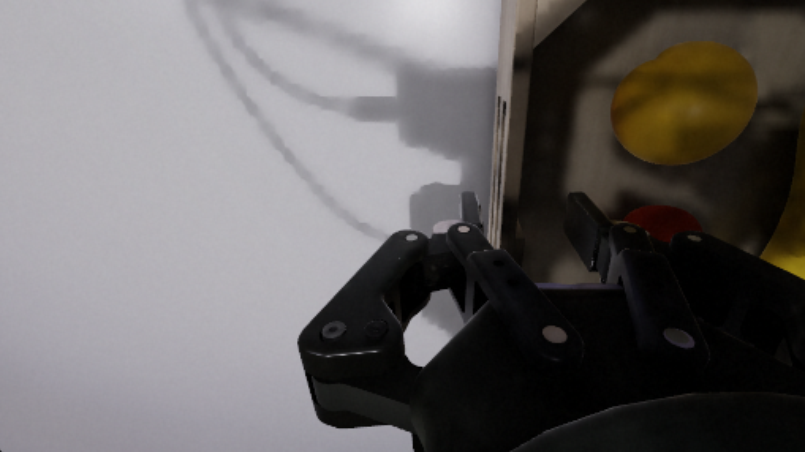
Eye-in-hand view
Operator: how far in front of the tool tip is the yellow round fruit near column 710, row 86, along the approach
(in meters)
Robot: 0.008
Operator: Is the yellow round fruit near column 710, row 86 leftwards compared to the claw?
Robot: No.
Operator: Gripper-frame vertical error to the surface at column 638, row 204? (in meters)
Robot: down 0.023
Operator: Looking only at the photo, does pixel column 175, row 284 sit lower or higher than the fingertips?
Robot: Lower.
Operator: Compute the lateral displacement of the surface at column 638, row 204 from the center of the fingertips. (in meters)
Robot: right 0.091
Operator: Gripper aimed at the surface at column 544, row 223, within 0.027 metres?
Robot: No.
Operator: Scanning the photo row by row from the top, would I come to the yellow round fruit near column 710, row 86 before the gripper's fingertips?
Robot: Yes.
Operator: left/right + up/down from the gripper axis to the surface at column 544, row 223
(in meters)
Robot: right 0.032; down 0.039
